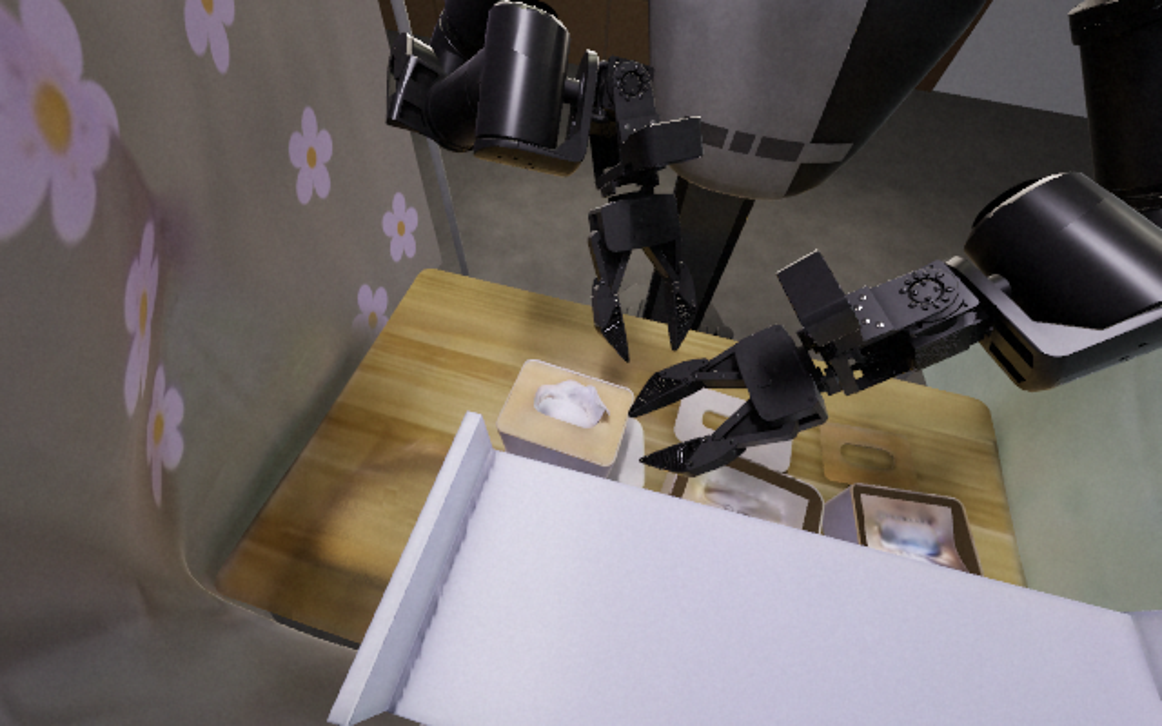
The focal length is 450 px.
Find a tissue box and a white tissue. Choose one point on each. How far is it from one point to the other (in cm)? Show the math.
Tissue box: pixel (581, 465), depth ≈ 50.2 cm
White tissue: pixel (590, 398), depth ≈ 50.8 cm
Gap across the image ≈ 7.5 cm
Depth gap = 50.8 − 50.2 = 0.6 cm
Straight-line distance = √(gap across the image² + depth gap²) = √(7.5² + 0.6²) = 7.5 cm
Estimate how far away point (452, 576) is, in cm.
26.0
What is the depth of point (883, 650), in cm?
24.9
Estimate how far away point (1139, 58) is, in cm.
37.1
